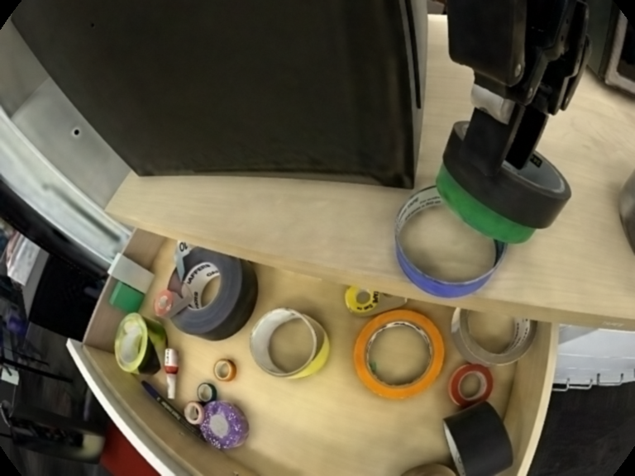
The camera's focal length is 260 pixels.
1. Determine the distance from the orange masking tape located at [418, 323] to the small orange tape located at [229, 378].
approximately 26.5 cm
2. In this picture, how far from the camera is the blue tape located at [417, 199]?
approximately 19.3 cm
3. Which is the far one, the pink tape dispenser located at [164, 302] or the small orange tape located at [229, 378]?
the pink tape dispenser
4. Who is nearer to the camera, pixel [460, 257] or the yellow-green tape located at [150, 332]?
pixel [460, 257]
